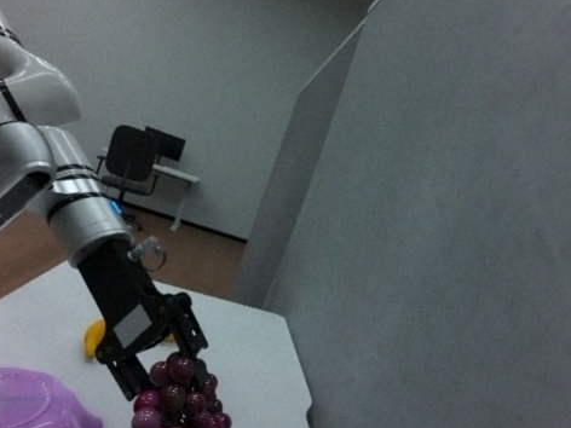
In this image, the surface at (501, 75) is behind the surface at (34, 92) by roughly 94 mm.
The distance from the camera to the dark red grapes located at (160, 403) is 260 mm.
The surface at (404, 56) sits 837 mm from the camera.
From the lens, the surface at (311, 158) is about 1525 mm away.
